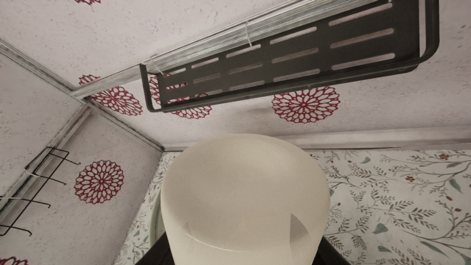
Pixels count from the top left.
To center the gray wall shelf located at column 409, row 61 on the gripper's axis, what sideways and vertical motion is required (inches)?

right 7.3 in, up 2.8 in

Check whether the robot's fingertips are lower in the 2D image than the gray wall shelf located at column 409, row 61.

yes

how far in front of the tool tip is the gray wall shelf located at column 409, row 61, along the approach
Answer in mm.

144 mm

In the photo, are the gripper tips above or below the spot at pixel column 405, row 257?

above

